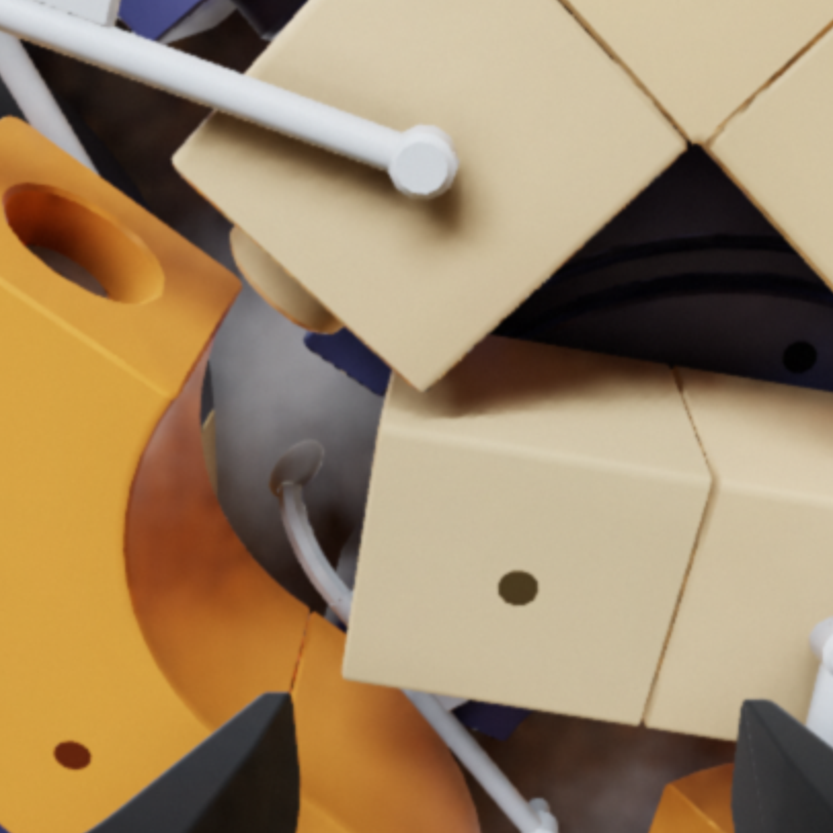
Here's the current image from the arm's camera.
- How far off is the white toy post seen at (74,7) from whoever took this picture (millimeters)? Number only.
= 92
- If I wanted my jaws lined up with the white toy post seen at (74,7), how far would I slide sideways (millimeters)?
= left by 39
- What's the depth to the light grey rod seen at (536,821) (millimeters)? Number only.
= 173
- Give me the side offset to the light grey rod seen at (536,821), measured from the fingertips. Give it in millimeters.
= right by 5
